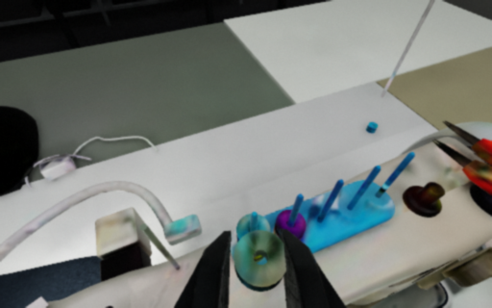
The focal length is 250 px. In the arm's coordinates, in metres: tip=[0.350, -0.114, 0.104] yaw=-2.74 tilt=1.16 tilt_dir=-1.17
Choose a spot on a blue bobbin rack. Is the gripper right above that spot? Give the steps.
Blue bobbin rack: pixel (323, 229)
Where the gripper would land: (254, 271)
Error right in the picture ≈ 0.052 m
Error up in the picture ≈ 0.029 m
Picture right, in the arm's axes = (cos(yaw), sin(yaw)) = (cos(-2.74), sin(-2.74)) = (-0.920, -0.391)
Picture up, in the arm's axes = (-sin(yaw), cos(yaw)) = (0.391, -0.920)
Move = error right × picture right + error up × picture up = 0.052 × (-0.920, -0.391) + 0.029 × (0.391, -0.920) = (-0.037, -0.047) m
Goal = tip + move = (0.350, -0.114) + (-0.037, -0.047) = (0.313, -0.161) m
Length of the move = √((-0.037)² + (-0.047)²) = 0.060 m
Lined up (within 0.02 m)? 0.060 ≥ 0.02, so no
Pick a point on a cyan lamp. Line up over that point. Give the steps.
Cyan lamp: pixel (186, 223)
Where the gripper would land: (254, 271)
Error right in the picture ≈ -0.056 m
Error up in the picture ≈ 0.043 m
Picture right, in the arm's axes = (cos(yaw), sin(yaw)) = (cos(-2.74), sin(-2.74)) = (-0.920, -0.391)
Picture up, in the arm's axes = (-sin(yaw), cos(yaw)) = (0.391, -0.920)
Move = error right × picture right + error up × picture up = -0.056 × (-0.920, -0.391) + 0.043 × (0.391, -0.920) = (0.068, -0.018) m
Goal = tip + move = (0.350, -0.114) + (0.068, -0.018) = (0.418, -0.132) m
Length of the move = √(0.068² + (-0.018)²) = 0.070 m
Lined up to begin with (within 0.02 m)? 0.070 ≥ 0.02, so no
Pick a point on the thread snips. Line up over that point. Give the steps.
Thread snips: pixel (483, 150)
Where the gripper would land: (254, 271)
Error right in the picture ≈ 0.202 m
Error up in the picture ≈ 0.096 m
Picture right, in the arm's axes = (cos(yaw), sin(yaw)) = (cos(-2.74), sin(-2.74)) = (-0.920, -0.391)
Picture up, in the arm's axes = (-sin(yaw), cos(yaw)) = (0.391, -0.920)
Move = error right × picture right + error up × picture up = 0.202 × (-0.920, -0.391) + 0.096 × (0.391, -0.920) = (-0.148, -0.167) m
Goal = tip + move = (0.350, -0.114) + (-0.148, -0.167) = (0.202, -0.281) m
Length of the move = √((-0.148)² + (-0.167)²) = 0.223 m
Lined up to begin with (within 0.02 m)? 0.223 ≥ 0.02, so no
